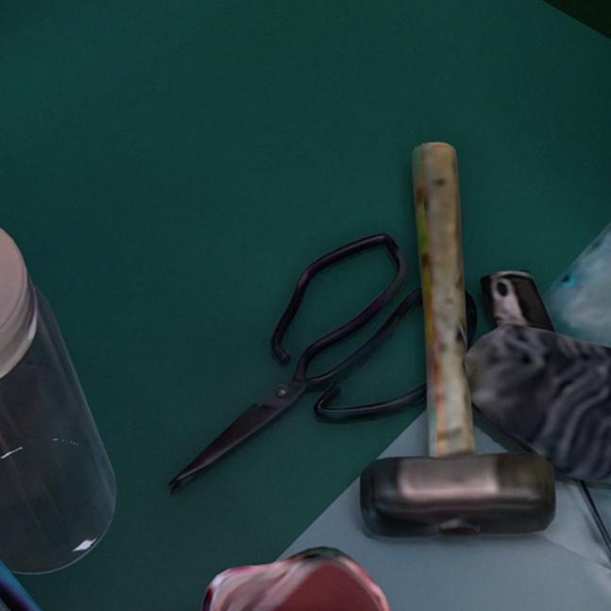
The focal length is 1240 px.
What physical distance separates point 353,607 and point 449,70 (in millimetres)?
343

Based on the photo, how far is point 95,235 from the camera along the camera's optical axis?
0.656 m

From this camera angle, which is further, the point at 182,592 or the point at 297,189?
the point at 297,189

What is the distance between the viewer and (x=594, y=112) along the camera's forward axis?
685 mm

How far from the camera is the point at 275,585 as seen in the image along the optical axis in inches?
18.66

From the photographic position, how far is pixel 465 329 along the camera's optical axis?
58.6 cm

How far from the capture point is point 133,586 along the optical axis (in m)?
0.544

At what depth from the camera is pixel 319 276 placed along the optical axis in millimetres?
633

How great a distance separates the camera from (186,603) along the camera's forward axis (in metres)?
0.538

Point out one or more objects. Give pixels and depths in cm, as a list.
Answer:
- hammer (453, 509): 52.7 cm
- black scissors (291, 385): 58.9 cm

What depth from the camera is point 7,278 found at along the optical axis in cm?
42.1

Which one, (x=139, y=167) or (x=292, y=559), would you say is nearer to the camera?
(x=292, y=559)

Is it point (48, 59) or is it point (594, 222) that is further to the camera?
point (48, 59)

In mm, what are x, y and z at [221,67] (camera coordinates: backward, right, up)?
(-721, -49, 138)

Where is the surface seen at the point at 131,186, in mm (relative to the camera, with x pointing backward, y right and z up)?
(-674, -94, 65)

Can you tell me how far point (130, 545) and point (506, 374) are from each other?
0.186m

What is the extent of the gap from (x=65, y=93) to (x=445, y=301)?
269 millimetres

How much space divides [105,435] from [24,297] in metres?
0.177
